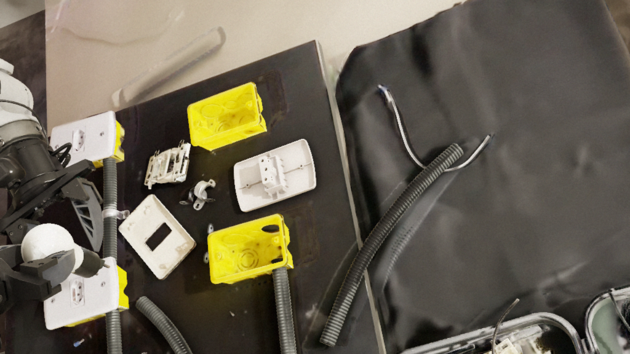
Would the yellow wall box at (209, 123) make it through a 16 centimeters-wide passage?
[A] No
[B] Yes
[B]
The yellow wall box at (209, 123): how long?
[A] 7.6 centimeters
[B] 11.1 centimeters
[B]
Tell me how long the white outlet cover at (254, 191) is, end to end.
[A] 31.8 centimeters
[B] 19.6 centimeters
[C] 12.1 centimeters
[C]
